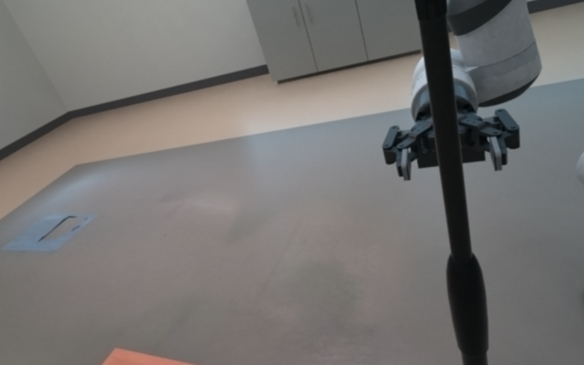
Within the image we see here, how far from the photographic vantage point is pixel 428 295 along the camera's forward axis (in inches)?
41.69

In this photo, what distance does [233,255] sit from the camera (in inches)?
57.87

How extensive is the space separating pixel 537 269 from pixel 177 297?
3.561 ft

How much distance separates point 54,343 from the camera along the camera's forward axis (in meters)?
1.344

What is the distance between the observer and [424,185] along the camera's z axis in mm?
1487

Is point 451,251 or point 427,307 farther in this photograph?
point 427,307

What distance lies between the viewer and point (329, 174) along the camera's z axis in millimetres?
1772

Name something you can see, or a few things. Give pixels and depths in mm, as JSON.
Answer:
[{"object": "black phone stand", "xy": [477, 332], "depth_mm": 393}]

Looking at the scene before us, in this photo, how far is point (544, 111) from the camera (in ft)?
5.547

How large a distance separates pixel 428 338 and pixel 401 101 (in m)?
1.566

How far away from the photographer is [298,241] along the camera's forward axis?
142.7cm

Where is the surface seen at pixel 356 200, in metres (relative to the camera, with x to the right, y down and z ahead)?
(0.249, 0.069, 1.538)

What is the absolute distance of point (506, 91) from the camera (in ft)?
1.860

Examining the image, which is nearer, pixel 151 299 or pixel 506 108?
pixel 151 299

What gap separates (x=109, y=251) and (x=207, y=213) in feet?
1.484

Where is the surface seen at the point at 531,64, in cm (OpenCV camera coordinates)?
(33.2, -16.3, 54.8)

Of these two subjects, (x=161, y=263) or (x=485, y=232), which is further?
(x=161, y=263)

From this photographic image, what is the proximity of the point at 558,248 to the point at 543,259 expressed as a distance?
0.197 ft
